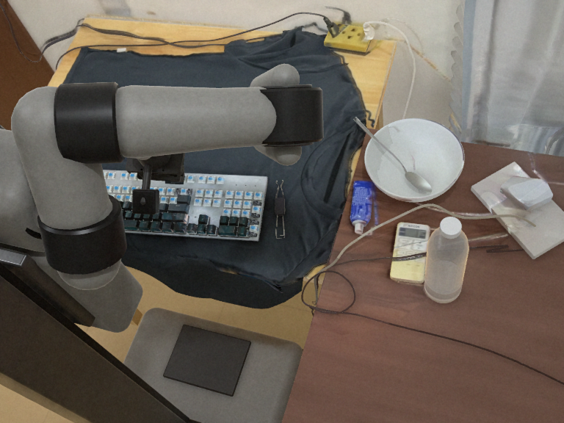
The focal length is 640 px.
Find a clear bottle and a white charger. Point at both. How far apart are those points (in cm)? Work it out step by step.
Clear bottle: pixel (446, 264), depth ≈ 93.8 cm
White charger: pixel (524, 188), depth ≈ 111.4 cm
Offset in the image plane ≈ 21.7 cm
Depth offset = 111.4 − 93.8 = 17.6 cm
Total distance = √(offset in the image plane² + depth offset²) = √(21.7² + 17.6²) = 27.9 cm
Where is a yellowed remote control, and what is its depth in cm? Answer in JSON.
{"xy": [417, 235], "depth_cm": 112.1}
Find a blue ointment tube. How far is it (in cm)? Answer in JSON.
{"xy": [358, 189], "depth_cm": 120.3}
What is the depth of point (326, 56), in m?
1.40
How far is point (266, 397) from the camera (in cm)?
159.9
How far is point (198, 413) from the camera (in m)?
1.61
